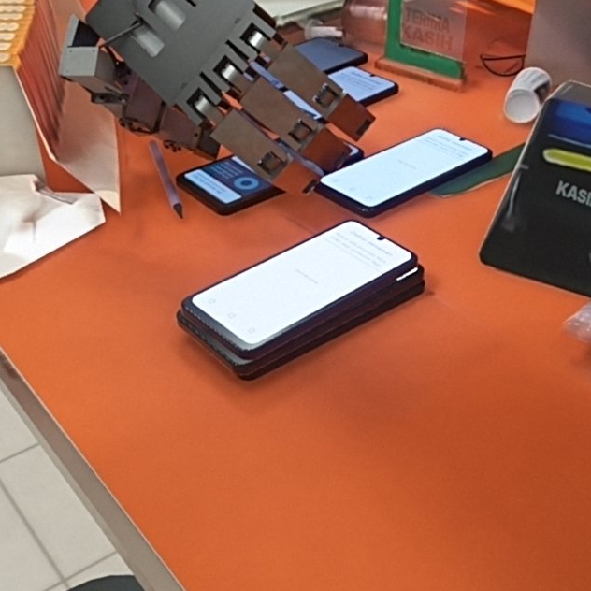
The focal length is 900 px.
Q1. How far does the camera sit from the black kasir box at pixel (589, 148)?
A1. 66.2 centimetres

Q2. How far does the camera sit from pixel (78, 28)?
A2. 72.7 centimetres

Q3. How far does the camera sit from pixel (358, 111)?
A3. 71.7 centimetres

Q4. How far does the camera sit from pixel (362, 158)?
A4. 83.3 centimetres

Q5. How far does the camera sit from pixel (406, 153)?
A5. 82.7 centimetres

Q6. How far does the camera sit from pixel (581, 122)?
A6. 67.7 centimetres

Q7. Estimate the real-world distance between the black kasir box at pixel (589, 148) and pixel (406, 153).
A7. 20.5 centimetres

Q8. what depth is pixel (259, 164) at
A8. 70.3 centimetres

